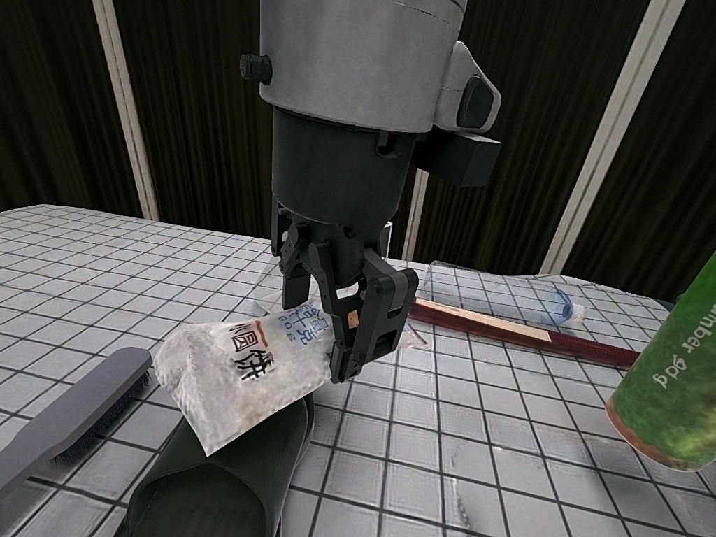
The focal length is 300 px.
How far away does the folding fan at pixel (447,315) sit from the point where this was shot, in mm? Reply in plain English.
It's 429 mm away.
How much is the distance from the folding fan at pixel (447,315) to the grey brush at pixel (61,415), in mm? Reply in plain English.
It's about 406 mm.
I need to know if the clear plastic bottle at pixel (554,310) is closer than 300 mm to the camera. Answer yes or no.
no
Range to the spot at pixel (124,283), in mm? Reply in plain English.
464 mm.
